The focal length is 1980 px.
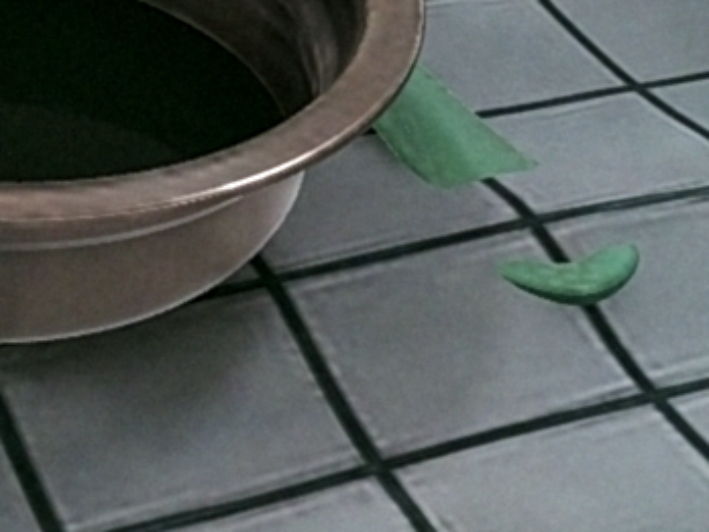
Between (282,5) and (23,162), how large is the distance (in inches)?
2.07

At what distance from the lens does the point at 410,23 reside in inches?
11.63

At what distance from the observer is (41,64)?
332mm

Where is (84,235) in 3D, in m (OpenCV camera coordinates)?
(-0.036, -0.004, 0.262)

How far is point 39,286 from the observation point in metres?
0.269

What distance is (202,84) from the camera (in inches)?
13.18

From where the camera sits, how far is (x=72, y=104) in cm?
32.4

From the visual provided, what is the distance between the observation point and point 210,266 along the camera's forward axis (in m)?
0.286

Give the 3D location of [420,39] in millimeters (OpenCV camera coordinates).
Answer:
(10, -33, 293)

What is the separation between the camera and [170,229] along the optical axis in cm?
27.3

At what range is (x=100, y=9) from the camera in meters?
0.349
